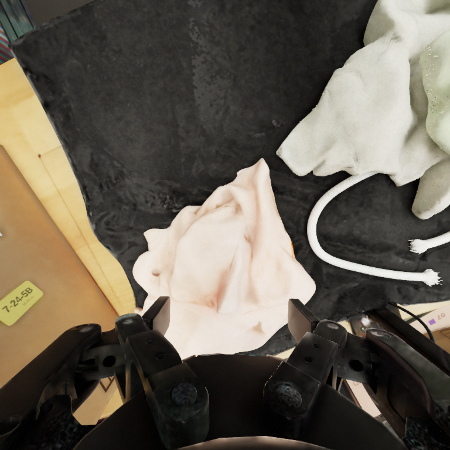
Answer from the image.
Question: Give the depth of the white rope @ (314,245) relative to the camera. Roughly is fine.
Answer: 0.29 m

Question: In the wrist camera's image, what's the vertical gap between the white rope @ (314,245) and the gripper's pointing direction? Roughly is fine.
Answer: up by 0.03 m

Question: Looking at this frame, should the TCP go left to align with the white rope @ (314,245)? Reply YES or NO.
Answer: NO

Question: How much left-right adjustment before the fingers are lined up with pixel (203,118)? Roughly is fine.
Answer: left by 0.03 m

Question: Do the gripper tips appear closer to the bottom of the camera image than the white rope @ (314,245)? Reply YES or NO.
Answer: YES

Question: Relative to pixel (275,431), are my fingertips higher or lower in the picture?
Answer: higher

